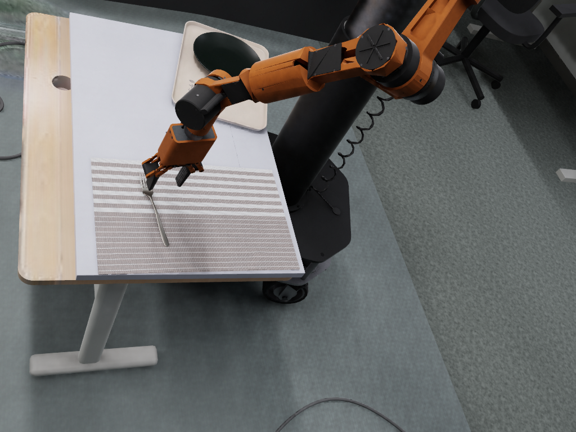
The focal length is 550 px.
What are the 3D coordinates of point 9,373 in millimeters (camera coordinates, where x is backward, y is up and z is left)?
(-1480, -422, 744)

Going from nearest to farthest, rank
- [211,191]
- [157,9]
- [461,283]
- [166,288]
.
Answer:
[211,191] < [166,288] < [461,283] < [157,9]

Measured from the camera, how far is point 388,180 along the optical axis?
2.577 metres

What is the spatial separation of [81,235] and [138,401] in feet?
2.194

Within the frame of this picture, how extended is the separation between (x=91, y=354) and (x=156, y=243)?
0.508m

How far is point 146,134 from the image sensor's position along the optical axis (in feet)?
4.372

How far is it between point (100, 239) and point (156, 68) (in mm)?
571

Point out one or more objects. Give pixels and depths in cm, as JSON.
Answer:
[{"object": "silver metal fork", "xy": [163, 239], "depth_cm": 117.7}]

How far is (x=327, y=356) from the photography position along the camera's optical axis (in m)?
1.900

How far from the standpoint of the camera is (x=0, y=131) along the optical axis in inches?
74.86

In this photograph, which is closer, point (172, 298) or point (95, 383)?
point (95, 383)

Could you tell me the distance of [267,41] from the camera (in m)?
2.837

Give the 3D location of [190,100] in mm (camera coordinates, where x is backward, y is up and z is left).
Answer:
(-811, 169, 143)

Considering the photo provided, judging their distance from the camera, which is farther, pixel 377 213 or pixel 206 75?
pixel 377 213

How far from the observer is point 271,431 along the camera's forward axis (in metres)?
1.672

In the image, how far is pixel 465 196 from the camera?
2744 mm

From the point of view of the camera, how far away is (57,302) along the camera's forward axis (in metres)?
1.640

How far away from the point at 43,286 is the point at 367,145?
160.5cm
